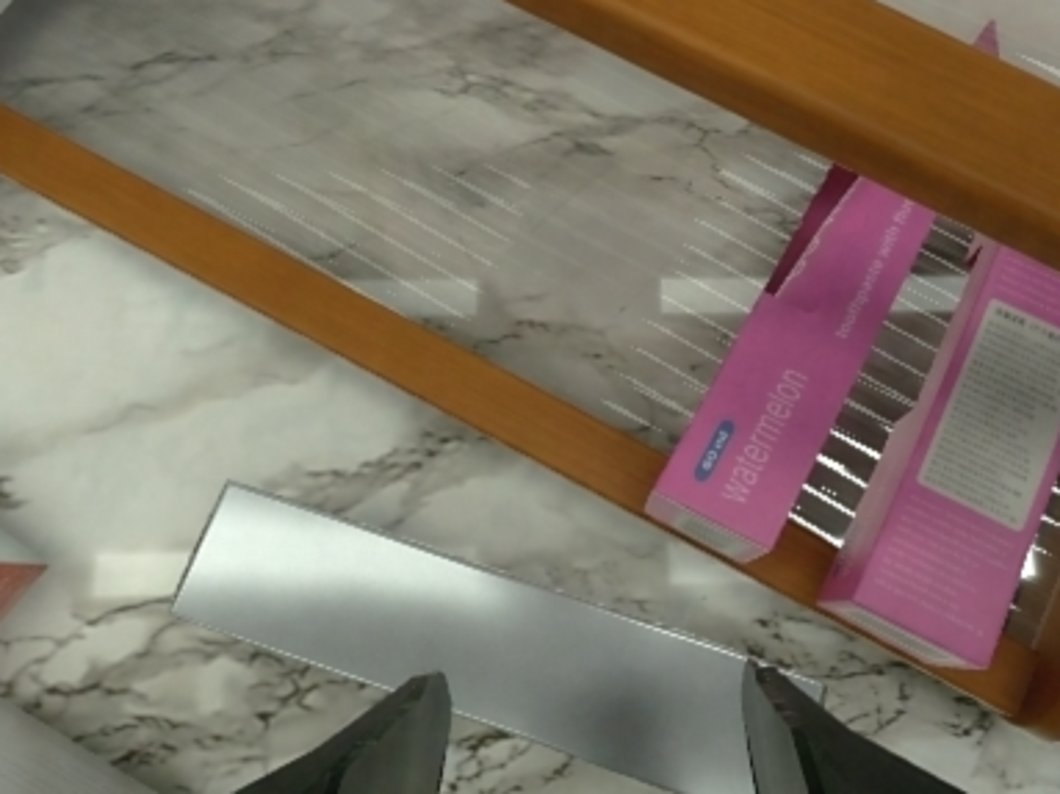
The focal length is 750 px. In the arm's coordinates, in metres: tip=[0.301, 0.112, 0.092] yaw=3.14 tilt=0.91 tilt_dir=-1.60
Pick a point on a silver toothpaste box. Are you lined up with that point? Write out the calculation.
Silver toothpaste box: at (557, 668)
Going straight down, the gripper lands at: (598, 640)
Gap right in the image ≈ -0.010 m
Gap up in the image ≈ -0.007 m
Image right, in the arm's axes = (cos(yaw), sin(yaw)) = (cos(3.14), sin(3.14)) = (-1.000, 0.002)
Image up, in the arm's axes = (-sin(yaw), cos(yaw)) = (-0.002, -1.000)
Move = gap right × image right + gap up × image up = -0.010 × (-1.000, 0.002) + (-0.007) × (-0.002, -1.000) = (0.010, 0.007) m
New position = tip + move = (0.301, 0.112) + (0.010, 0.007) = (0.311, 0.119) m
Length of the move = √(0.010² + 0.007²) = 0.012 m
Lined up (within 0.02 m)? 0.012 < 0.02, so yes
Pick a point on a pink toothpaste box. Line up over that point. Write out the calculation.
Pink toothpaste box: at (986, 513)
Going straight down, the gripper lands at: (598, 640)
Gap right in the image ≈ 0.100 m
Gap up in the image ≈ 0.028 m
Image right, in the arm's axes = (cos(yaw), sin(yaw)) = (cos(3.14), sin(3.14)) = (-1.000, 0.002)
Image up, in the arm's axes = (-sin(yaw), cos(yaw)) = (-0.002, -1.000)
Move = gap right × image right + gap up × image up = 0.100 × (-1.000, 0.002) + 0.028 × (-0.002, -1.000) = (-0.100, -0.028) m
New position = tip + move = (0.301, 0.112) + (-0.100, -0.028) = (0.201, 0.084) m
Length of the move = √((-0.100)² + (-0.028)²) = 0.104 m
Lined up before moving (within 0.02 m)? 0.104 ≥ 0.02, so no
